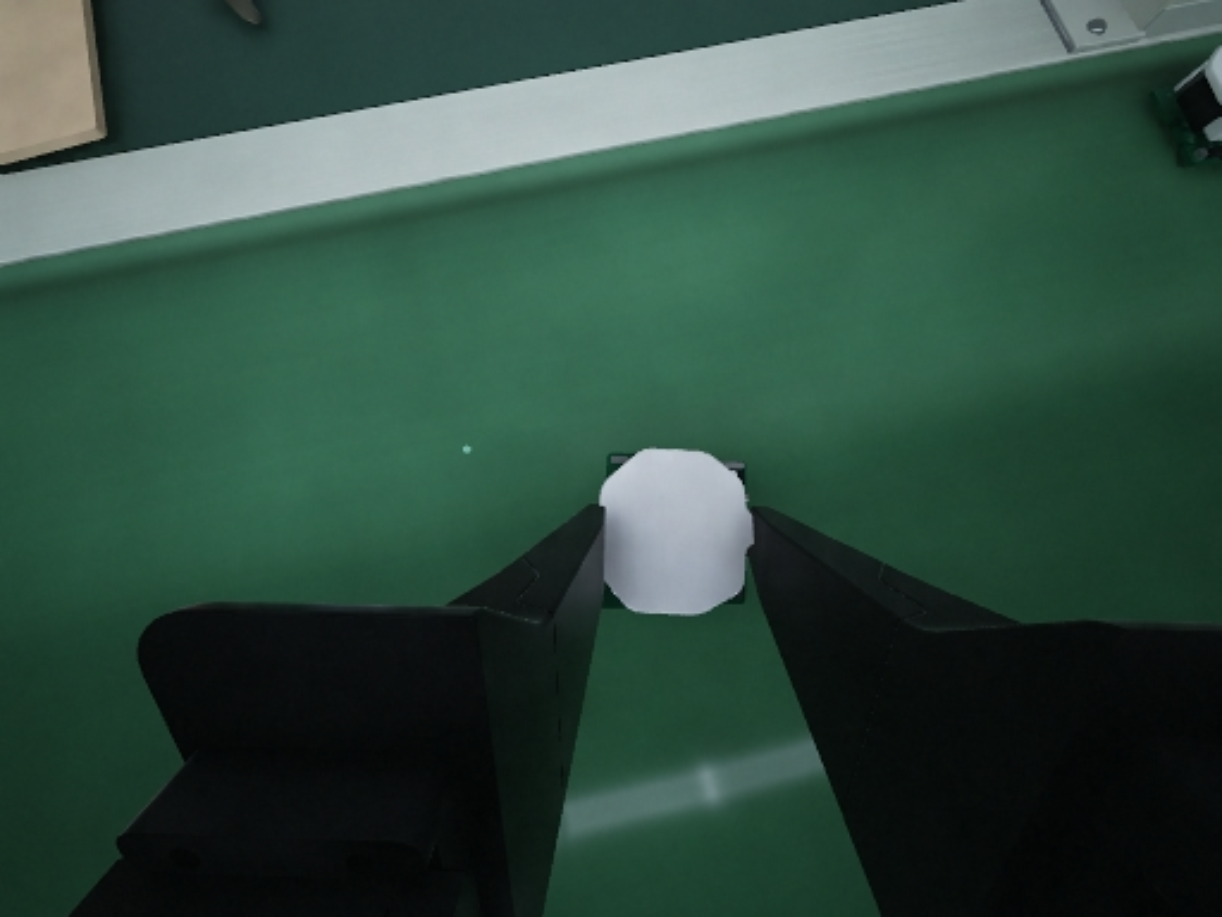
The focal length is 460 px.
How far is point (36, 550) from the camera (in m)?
0.153
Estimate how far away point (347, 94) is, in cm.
19.0
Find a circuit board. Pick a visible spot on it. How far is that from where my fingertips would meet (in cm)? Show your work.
Where the fingertips would meet: pixel (668, 526), depth ≈ 11.1 cm
Circuit board: pixel (700, 545), depth ≈ 10.3 cm
Forward = object depth − fingertip depth = 10.3 − 11.1 = -0.8 cm
Right of the fingertips ≈ 0.6 cm
Down from the fingertips ≈ 0.3 cm
Straight-line distance = √(forward² + right² + down²) = √((-0.8)² + 0.6² + 0.3²) = 1.0 cm
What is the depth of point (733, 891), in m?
0.134
